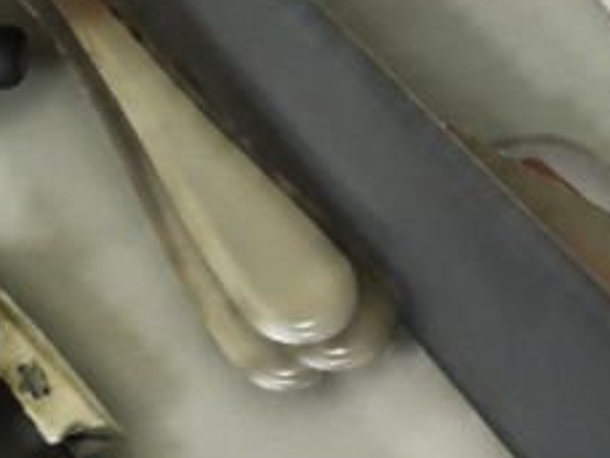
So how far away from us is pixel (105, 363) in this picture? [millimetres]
236 millimetres

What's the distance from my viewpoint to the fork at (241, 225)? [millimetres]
230 millimetres

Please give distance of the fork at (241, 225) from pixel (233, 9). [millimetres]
51 millimetres

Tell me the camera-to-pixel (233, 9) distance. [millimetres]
249 millimetres

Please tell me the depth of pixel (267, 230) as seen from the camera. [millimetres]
229 millimetres

